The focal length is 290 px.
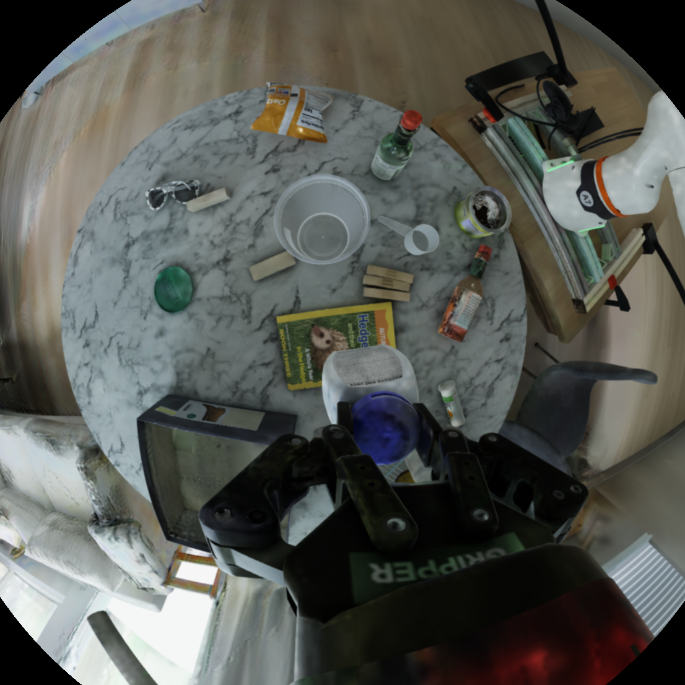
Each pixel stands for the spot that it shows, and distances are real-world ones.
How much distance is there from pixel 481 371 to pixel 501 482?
45.3cm

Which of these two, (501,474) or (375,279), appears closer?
(501,474)

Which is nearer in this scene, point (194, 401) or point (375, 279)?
point (375, 279)

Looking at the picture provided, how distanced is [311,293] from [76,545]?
71.90 inches

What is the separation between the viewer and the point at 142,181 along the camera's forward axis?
410 millimetres

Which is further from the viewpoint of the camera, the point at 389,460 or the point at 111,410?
the point at 111,410

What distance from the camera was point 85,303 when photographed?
0.44m

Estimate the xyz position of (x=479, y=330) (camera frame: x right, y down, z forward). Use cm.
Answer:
(25.9, -2.5, 50.2)

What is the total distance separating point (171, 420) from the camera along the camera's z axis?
0.40 m

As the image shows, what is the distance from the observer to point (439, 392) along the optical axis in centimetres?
52.0

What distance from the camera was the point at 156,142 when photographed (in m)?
0.40

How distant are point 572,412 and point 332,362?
1196mm

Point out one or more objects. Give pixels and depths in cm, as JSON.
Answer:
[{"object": "chair", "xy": [555, 386], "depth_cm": 86.3}, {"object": "plastic container", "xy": [319, 214], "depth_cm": 44.9}, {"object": "white checkered sunglasses", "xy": [157, 199], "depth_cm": 40.9}, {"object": "green bottle", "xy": [384, 167], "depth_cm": 38.2}, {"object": "red sauce bottle", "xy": [469, 298], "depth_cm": 44.0}, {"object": "green disc", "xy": [181, 288], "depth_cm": 45.3}]

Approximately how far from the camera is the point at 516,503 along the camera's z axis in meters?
0.09

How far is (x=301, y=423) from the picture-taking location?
1.692 ft

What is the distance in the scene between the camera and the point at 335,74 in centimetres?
100.1

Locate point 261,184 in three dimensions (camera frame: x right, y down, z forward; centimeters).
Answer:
(-13.8, -27.4, 43.4)

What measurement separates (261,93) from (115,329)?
54.8 centimetres
